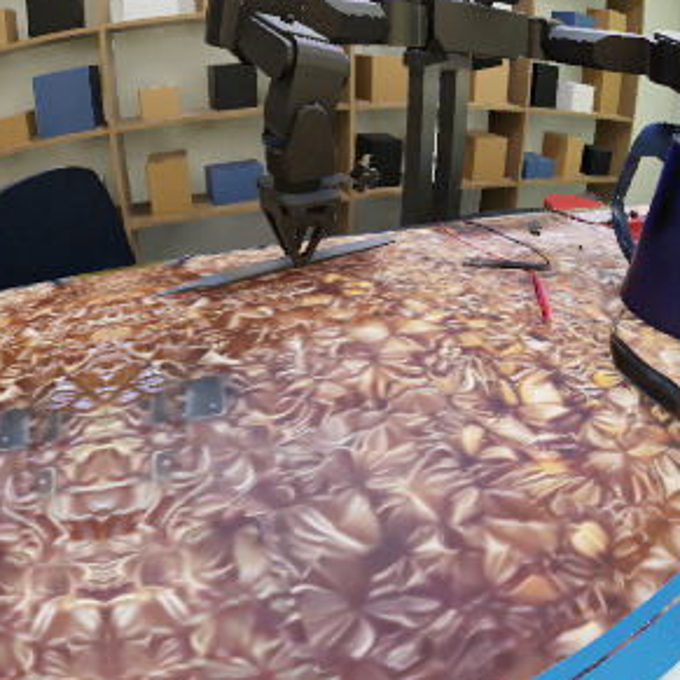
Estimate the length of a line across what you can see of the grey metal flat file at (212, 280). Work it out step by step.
Real span ≈ 16.7 cm
Edges: (157, 295), (291, 261)
Span in the image = √((291 - 157)² + (295 - 261)²) = 138 px
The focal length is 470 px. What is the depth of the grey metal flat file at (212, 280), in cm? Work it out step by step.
Depth = focal length · real span / span in the image = 470 · 16.7 / 138 = 56.9 cm
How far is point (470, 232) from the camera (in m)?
0.706
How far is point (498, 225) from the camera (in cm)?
73.4
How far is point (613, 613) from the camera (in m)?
0.201
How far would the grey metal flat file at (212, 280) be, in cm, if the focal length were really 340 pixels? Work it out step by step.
Depth = focal length · real span / span in the image = 340 · 16.7 / 138 = 41.1 cm
